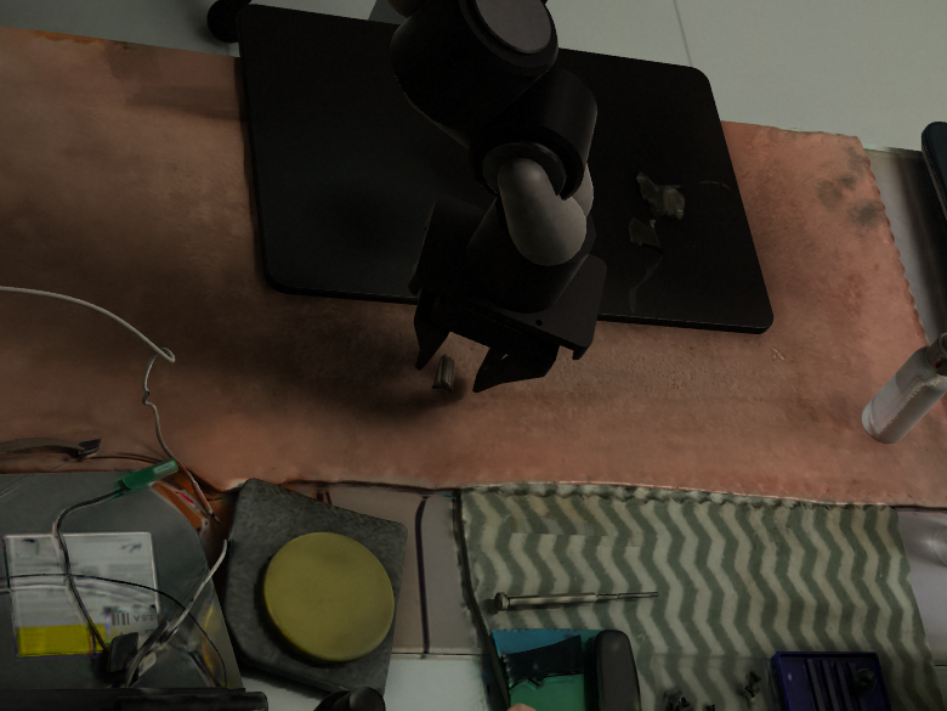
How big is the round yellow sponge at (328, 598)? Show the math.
True size ≈ 7.2 cm
Edges: (279, 549), (376, 646)
Size in pixels = √((376 - 279)² + (646 - 549)²) = 137 px
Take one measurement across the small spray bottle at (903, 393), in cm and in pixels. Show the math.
True size ≈ 3.0 cm
Edges: (888, 380), (925, 414)
Size in pixels = √((925 - 888)² + (414 - 380)²) = 50 px
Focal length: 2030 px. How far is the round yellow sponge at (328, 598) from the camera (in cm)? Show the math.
Depth = focal length · true size / size in pixels = 2030 · 7.2 / 137 = 106.7 cm
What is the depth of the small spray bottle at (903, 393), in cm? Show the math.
Depth = focal length · true size / size in pixels = 2030 · 3.0 / 50 = 121.8 cm
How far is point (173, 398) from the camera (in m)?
1.098
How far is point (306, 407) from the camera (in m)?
1.127
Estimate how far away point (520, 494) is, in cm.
115.0
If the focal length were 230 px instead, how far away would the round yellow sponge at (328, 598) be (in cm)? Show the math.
Depth = focal length · true size / size in pixels = 230 · 7.2 / 137 = 12.1 cm
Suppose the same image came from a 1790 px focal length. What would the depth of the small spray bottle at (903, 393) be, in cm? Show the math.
Depth = focal length · true size / size in pixels = 1790 · 3.0 / 50 = 107.4 cm
